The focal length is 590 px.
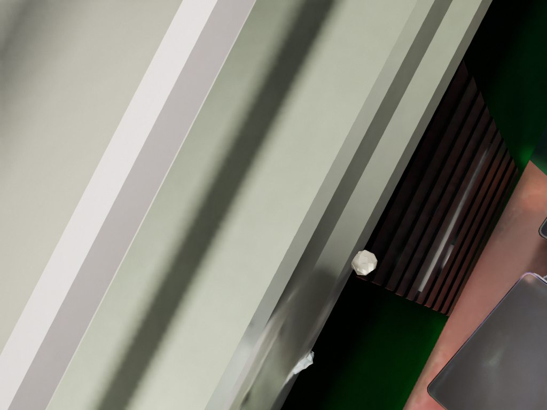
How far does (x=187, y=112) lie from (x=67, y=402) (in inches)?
11.92

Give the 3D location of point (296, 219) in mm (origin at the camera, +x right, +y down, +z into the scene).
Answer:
(17, 10, 430)

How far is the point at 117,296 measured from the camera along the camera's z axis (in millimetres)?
480

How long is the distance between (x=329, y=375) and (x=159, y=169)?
61.0 cm

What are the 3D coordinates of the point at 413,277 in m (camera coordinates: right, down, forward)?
(0.146, 0.075, 0.615)

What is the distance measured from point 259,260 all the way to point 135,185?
169mm

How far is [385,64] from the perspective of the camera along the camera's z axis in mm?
426

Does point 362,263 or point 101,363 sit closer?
point 362,263

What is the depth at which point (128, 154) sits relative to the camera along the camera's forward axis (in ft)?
0.914

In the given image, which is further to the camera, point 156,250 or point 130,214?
point 156,250

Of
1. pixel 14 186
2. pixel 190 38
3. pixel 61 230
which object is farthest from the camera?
pixel 14 186

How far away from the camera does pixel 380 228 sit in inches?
20.00

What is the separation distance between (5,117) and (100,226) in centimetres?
38.3

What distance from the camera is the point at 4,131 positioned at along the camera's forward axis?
58.9 cm

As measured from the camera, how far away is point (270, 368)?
0.437 metres

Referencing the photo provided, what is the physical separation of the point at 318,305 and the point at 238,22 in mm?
222

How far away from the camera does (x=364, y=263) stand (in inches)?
17.07

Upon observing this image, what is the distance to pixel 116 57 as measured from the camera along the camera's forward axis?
21.48 inches

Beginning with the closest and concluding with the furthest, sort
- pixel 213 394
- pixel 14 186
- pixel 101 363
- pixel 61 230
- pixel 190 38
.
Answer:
pixel 190 38 → pixel 213 394 → pixel 101 363 → pixel 61 230 → pixel 14 186

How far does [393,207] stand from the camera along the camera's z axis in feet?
1.688

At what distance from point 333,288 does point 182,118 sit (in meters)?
0.198

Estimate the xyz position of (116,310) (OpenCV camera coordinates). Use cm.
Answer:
(-12.7, 8.6, 47.7)

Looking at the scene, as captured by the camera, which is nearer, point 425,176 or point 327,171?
point 327,171
